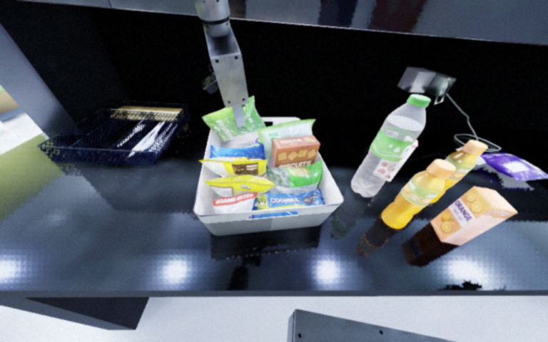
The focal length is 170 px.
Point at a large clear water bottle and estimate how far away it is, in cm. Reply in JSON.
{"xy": [383, 163], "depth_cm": 35.9}
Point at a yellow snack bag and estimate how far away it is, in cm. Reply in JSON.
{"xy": [241, 186], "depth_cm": 31.0}
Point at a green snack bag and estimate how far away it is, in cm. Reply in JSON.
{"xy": [289, 184], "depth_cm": 33.7}
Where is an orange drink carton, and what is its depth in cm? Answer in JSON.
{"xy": [459, 230], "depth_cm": 32.8}
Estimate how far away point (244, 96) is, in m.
0.300
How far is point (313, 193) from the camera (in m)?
0.360
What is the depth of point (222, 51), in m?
0.248
